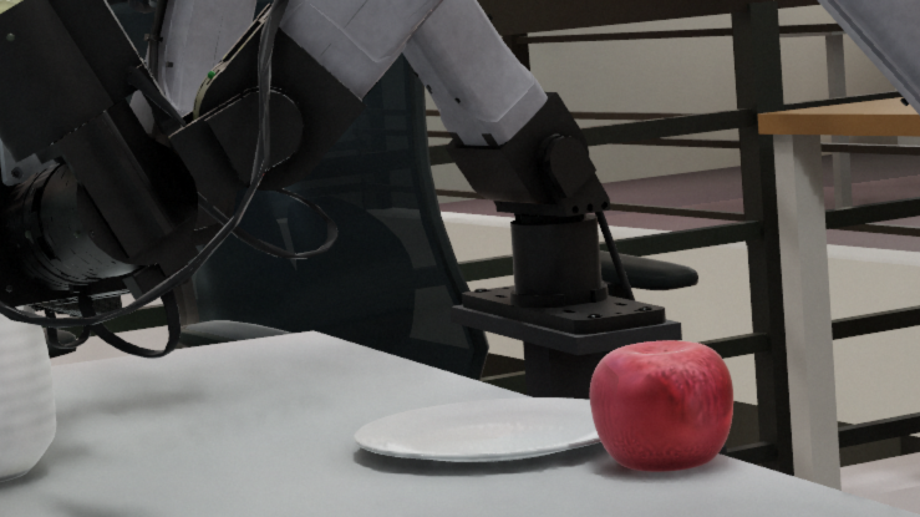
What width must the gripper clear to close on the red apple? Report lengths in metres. 0.07 meters
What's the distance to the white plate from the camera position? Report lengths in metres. 1.32 meters
